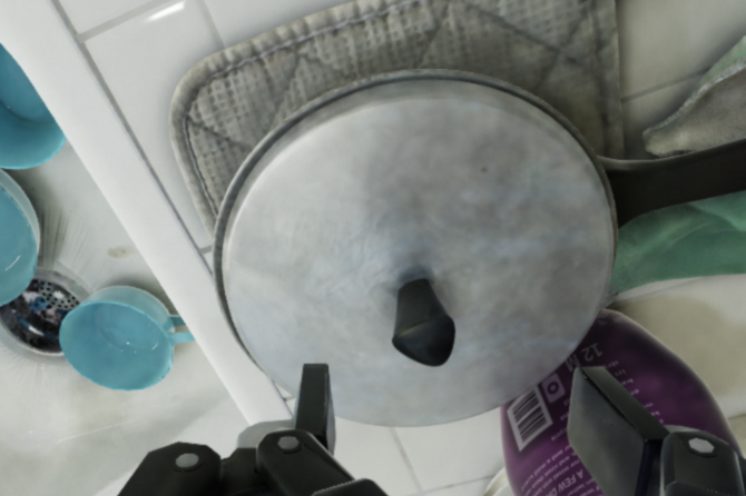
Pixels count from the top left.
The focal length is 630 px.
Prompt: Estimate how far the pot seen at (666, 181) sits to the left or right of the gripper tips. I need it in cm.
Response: 10.1 cm right, approximately.

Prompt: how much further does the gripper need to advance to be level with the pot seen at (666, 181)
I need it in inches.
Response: 3.9 in.

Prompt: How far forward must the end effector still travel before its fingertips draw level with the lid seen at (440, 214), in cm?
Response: It's 7.4 cm.

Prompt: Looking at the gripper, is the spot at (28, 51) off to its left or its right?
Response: That's left.

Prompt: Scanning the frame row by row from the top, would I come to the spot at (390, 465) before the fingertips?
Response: No.

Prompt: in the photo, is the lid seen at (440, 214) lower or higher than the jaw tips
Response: The lid seen at (440, 214) is higher in the photo.

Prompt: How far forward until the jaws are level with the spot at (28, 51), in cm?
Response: 13.6 cm or so.

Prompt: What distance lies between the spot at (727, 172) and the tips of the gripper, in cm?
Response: Estimated at 16.2 cm.

